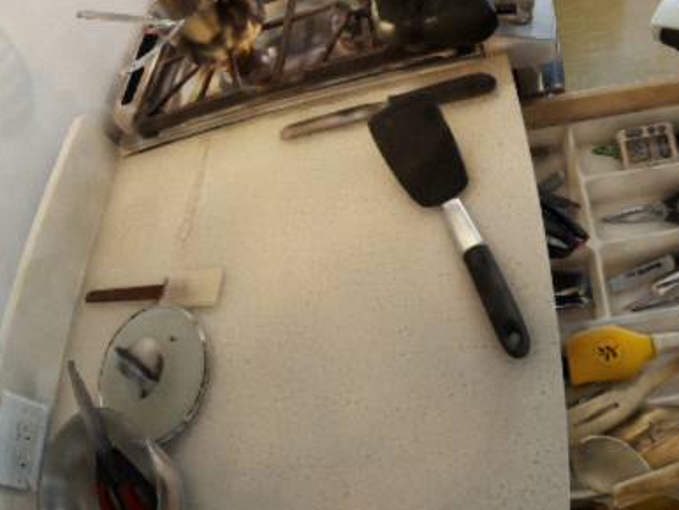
Q1. is the knife located at (465,83) further away than 20 cm from cam
(yes/no)
A1. yes

Q2. Which is the far one, pixel (138,132) or the saucepan located at (210,14)?
A2. pixel (138,132)

Q3. Pick the nearer of pixel (579,278) and pixel (511,364).
A3. pixel (511,364)

Q4. At what distance from the camera does pixel (554,458) appear? (Unit: centimetres)
A4. 37.5 cm

Q5. Identify the one closer to the camera: pixel (433,482) or pixel (310,394).
A5. pixel (433,482)

Q6. What's the depth to pixel (220,231)? (Unit: centimetres)
A6. 63.4 cm

Q7. Judging from the image, how far is the saucepan located at (210,14) from the knife located at (465,83)? (Unit: centimetres)
A7. 36.4 cm

